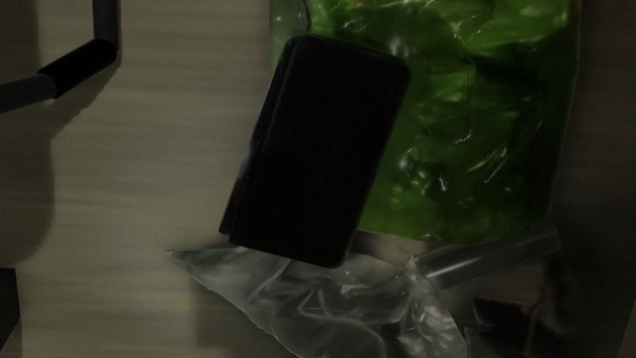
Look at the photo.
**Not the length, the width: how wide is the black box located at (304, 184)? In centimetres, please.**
8.7

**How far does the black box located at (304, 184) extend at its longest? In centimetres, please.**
15.3

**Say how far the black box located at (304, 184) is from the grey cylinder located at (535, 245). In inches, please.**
7.5

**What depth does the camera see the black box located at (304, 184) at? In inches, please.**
17.0

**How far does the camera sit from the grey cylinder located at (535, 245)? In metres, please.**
0.493

